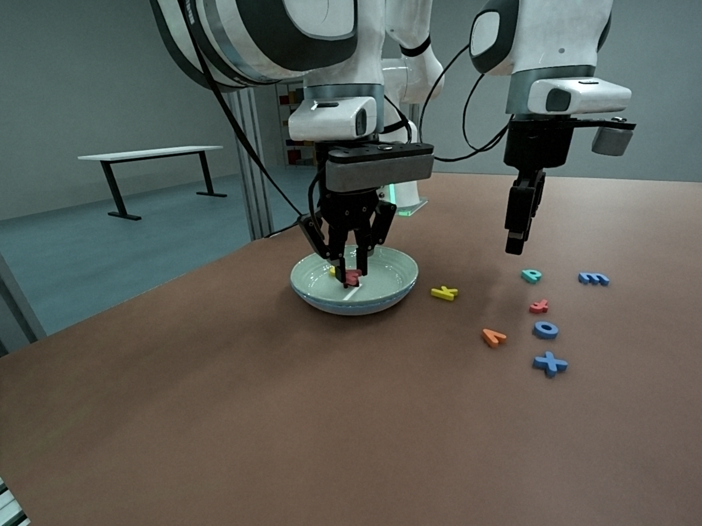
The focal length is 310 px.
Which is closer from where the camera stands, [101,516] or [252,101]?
[101,516]

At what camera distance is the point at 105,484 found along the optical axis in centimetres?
24.2

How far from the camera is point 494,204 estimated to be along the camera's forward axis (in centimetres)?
95.6

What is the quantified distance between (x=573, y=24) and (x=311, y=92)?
0.934 feet

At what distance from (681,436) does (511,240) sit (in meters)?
0.264

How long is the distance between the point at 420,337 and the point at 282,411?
0.187 metres

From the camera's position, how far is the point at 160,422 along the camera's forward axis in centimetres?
29.0

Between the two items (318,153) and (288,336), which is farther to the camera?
(288,336)

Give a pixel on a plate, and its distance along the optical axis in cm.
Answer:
[352,310], 40.3 cm

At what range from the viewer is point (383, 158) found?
11.30 inches

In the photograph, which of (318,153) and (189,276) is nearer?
(318,153)

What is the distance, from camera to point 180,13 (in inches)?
10.12

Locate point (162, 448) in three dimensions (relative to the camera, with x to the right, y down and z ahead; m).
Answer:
(-0.164, 0.161, 0.267)

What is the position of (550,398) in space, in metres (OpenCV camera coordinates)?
(0.194, 0.132, 0.298)

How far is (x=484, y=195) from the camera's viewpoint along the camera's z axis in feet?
3.494

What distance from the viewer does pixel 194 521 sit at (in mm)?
216

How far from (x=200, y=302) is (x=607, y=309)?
599mm

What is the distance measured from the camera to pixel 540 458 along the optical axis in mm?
247
